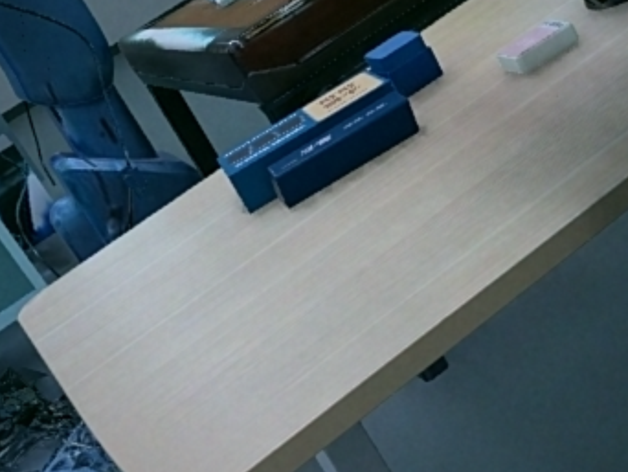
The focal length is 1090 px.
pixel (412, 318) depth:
32.2 in
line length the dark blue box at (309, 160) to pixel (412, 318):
14.7 in
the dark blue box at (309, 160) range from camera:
45.5 in
